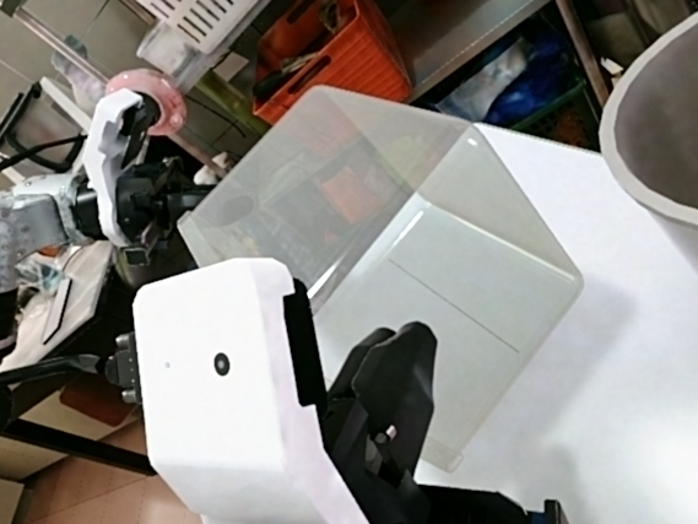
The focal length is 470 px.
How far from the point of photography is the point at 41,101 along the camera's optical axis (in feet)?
3.746

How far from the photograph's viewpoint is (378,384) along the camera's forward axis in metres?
0.171

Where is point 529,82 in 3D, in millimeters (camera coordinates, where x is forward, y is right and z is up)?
(1049, 355, 380)

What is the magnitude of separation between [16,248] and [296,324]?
30.6 centimetres

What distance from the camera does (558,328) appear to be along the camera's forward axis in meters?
0.310

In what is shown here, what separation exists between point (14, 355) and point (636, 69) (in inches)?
57.46

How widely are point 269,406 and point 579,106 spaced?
1118mm

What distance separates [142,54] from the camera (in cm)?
89.6

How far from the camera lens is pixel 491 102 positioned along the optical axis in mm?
1079

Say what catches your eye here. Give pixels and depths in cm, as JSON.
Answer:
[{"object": "orange basket", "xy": [334, 53], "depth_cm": 88.5}]

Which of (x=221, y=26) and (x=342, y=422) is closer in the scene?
(x=342, y=422)

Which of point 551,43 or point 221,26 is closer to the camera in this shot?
point 221,26

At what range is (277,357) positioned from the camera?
0.345 ft

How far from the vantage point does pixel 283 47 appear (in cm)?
120.4

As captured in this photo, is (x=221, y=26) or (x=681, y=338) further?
(x=221, y=26)

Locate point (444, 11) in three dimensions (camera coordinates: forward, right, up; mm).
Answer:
(1074, 194, 563)

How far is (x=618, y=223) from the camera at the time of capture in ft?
1.044

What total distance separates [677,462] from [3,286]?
42.0 cm
